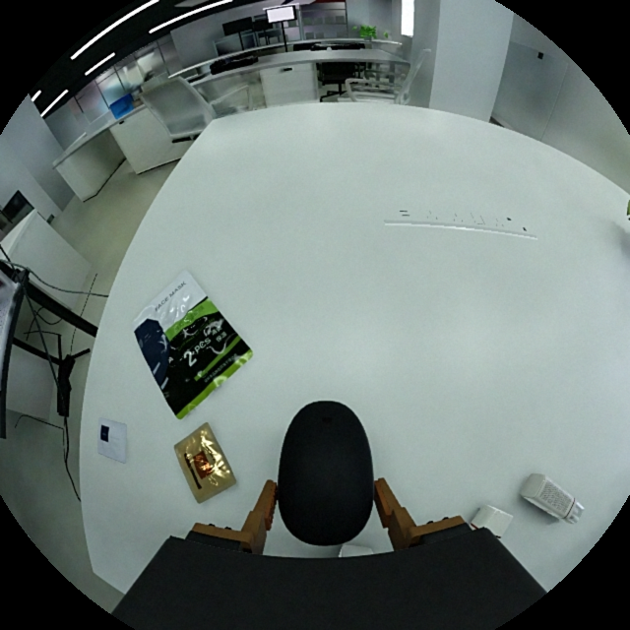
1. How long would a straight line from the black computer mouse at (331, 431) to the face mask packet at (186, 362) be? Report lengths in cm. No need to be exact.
19 cm
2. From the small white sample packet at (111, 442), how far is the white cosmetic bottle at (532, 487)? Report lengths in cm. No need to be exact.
49 cm
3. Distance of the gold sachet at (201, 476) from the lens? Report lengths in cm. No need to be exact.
20 cm
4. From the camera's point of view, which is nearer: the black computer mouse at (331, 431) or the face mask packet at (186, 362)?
the black computer mouse
